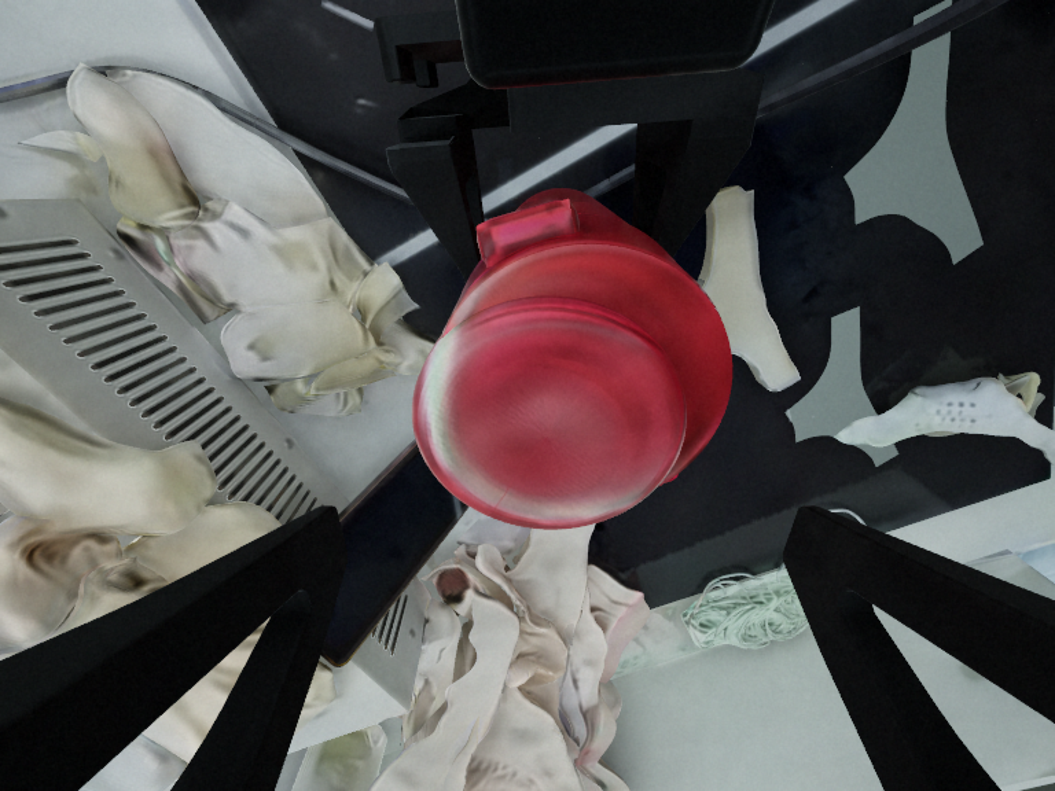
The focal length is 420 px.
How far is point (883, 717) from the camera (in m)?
0.062
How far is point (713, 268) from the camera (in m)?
0.271
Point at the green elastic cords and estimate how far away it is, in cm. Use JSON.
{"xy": [743, 610], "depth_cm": 41.8}
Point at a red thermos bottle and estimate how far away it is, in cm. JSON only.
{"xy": [584, 317], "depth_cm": 7.9}
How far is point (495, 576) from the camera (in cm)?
34.0
